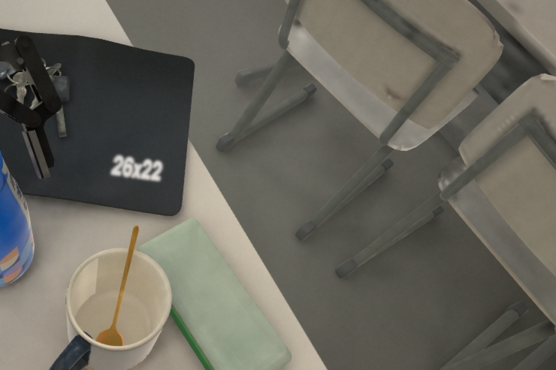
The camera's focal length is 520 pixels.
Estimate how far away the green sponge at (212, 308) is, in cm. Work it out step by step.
True size ≈ 7.1 cm
Endpoints: (180, 330), (244, 287)
Size in pixels = √((244 - 180)² + (330 - 287)²) = 77 px
Depth = focal length · true size / size in pixels = 520 · 7.1 / 77 = 47.9 cm
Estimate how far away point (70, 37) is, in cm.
63.3
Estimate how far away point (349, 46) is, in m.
1.054
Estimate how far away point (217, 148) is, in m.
1.563
